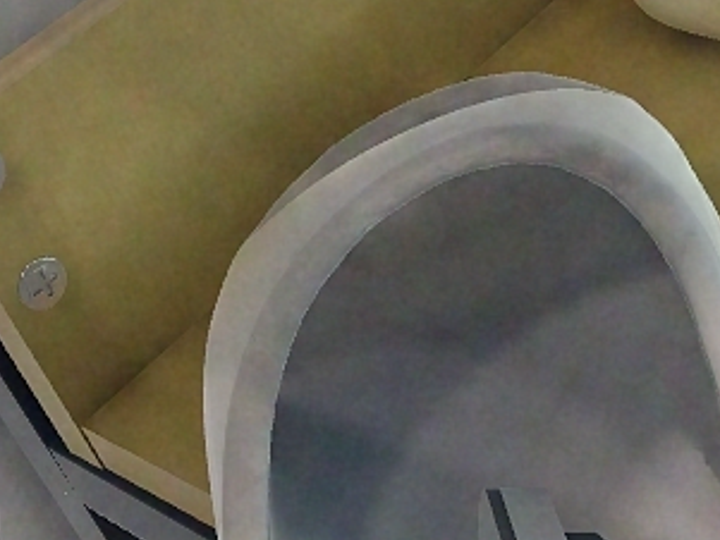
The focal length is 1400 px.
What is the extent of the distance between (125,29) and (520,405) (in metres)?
0.126

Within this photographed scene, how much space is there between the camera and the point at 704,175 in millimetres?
324

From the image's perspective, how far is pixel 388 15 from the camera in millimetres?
369

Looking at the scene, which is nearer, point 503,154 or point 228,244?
point 503,154

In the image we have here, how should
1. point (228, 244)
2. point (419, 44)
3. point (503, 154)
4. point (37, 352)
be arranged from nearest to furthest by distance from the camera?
point (503, 154) → point (37, 352) → point (228, 244) → point (419, 44)

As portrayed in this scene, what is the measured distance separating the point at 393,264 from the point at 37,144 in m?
0.083

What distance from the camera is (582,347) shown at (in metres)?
0.265

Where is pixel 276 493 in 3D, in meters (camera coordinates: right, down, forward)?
(-0.015, 0.041, 0.256)

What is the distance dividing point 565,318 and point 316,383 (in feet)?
0.170

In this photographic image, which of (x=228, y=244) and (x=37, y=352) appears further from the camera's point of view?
(x=228, y=244)

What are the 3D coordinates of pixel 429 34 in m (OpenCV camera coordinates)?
(0.019, -0.064, 0.382)

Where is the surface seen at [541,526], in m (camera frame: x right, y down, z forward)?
(0.018, 0.026, 0.143)

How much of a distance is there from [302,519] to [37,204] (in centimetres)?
10.1

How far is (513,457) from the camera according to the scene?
247 millimetres

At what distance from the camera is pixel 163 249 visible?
1.093 feet

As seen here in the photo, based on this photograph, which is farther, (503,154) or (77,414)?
(77,414)

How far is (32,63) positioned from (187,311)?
75mm

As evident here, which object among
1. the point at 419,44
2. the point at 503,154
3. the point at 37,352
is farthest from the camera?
the point at 419,44

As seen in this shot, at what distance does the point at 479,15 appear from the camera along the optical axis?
394mm

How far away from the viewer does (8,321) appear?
0.309m

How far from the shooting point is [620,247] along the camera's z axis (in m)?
0.286

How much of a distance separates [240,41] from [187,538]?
0.389ft

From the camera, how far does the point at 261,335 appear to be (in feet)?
0.718
